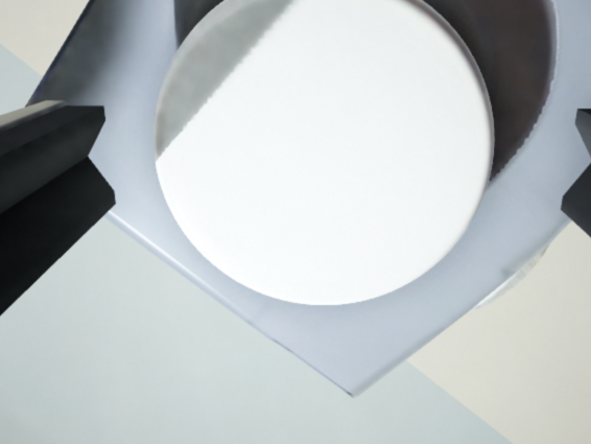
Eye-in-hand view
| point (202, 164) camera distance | 12.1 cm. |
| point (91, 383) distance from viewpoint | 111.2 cm. |
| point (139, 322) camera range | 105.9 cm. |
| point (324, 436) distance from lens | 111.6 cm. |
